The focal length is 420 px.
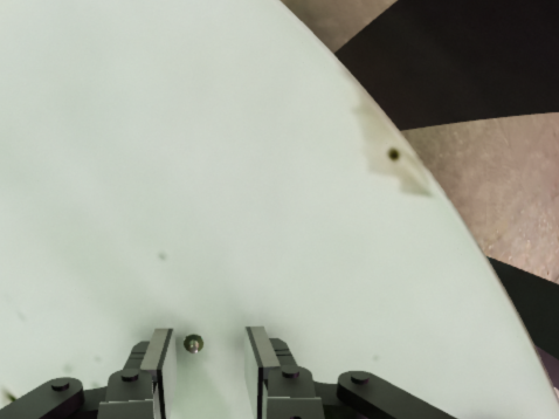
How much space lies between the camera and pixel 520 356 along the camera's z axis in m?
0.179

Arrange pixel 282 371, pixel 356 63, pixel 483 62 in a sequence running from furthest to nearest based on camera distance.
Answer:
pixel 356 63
pixel 483 62
pixel 282 371

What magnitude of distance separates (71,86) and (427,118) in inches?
17.25

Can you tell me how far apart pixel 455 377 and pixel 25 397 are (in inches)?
6.86

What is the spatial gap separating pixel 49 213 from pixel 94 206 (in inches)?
0.69

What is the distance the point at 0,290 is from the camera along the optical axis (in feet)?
0.445

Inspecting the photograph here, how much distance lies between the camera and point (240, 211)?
5.88 inches

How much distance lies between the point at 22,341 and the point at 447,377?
0.185 metres

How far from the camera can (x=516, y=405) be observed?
0.183 meters

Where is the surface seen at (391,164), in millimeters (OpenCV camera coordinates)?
(42, -18, 157)

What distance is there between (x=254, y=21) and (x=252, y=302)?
0.103 meters

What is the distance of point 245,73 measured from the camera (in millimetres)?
145

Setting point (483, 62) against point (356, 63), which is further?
point (356, 63)

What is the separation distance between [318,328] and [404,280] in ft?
0.129

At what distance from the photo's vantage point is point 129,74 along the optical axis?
13.8 centimetres

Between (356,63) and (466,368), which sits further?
(356,63)

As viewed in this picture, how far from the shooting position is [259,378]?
0.372ft

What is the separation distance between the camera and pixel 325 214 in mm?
155

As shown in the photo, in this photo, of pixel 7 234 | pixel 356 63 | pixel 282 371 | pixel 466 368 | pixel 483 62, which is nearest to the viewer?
pixel 282 371

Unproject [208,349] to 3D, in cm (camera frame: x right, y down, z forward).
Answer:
(-2.7, 5.3, 15.2)

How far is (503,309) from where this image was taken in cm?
17.4

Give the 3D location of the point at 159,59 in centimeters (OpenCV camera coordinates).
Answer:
(-4.0, -5.4, 13.9)
